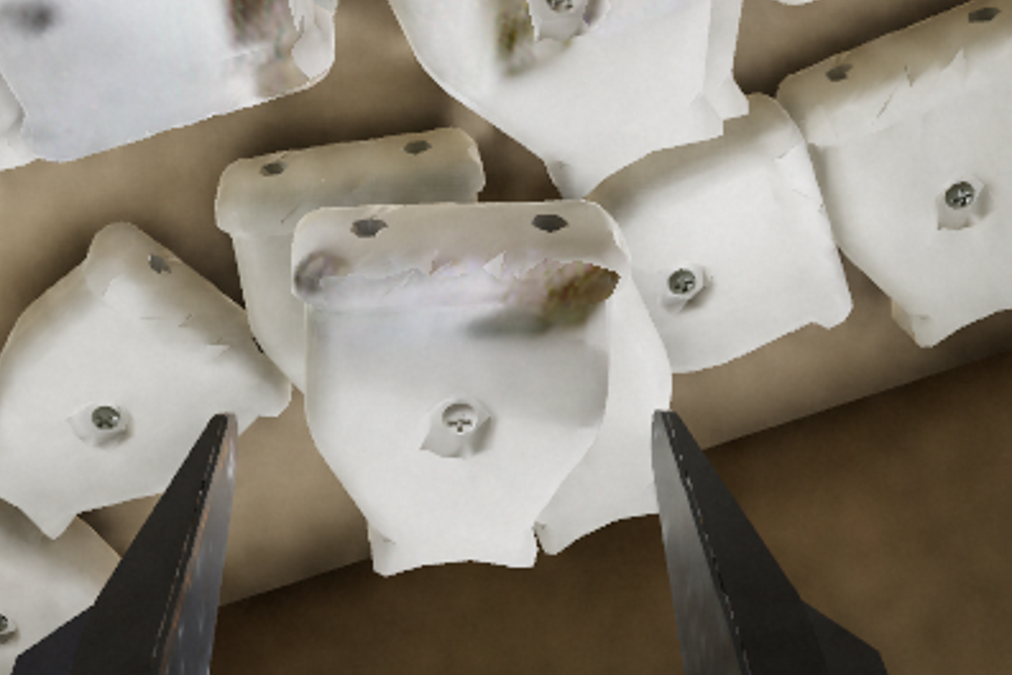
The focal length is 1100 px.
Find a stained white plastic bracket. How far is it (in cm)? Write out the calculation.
Location: (456, 366)
Edge pixels: (304, 392), (607, 382)
Span in the image = sqrt((607 - 304)^2 + (392 - 382)^2) = 303 px
Physical span: about 3.4 cm
Distance from the camera = focal length * physical span / span in the image = 1100 * 3.4 / 303 = 12.3 cm
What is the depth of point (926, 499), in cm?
16.6
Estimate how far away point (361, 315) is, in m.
0.116
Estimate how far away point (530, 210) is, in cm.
12.3
